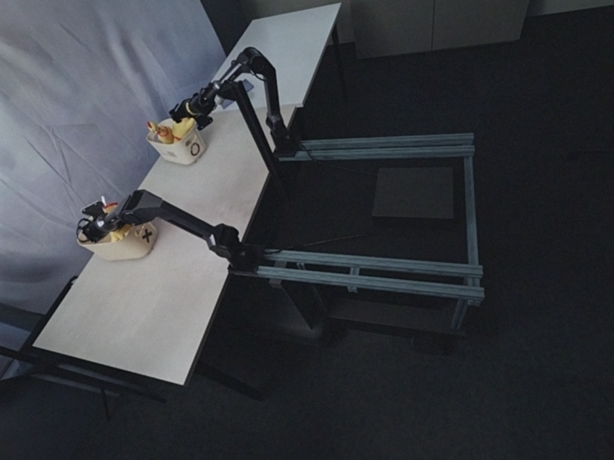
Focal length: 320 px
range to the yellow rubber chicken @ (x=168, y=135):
157 cm
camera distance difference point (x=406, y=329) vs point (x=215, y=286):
25 cm
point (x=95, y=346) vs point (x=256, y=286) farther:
Point (x=256, y=286)
